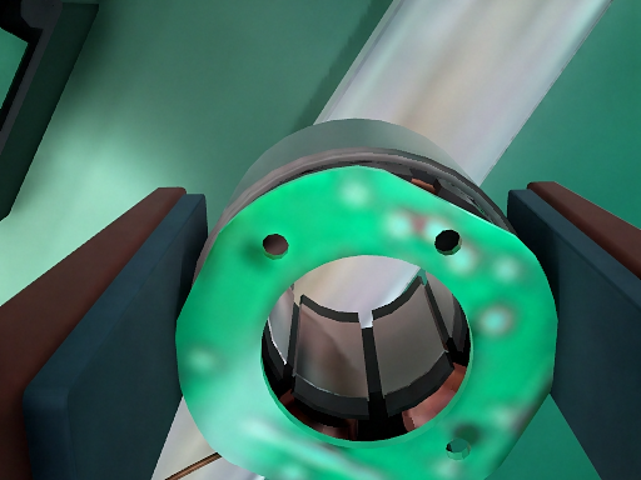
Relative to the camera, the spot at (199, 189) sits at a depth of 19.9 cm.
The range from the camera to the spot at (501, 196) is 17.9 cm.
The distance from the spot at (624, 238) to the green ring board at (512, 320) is 1.5 cm.
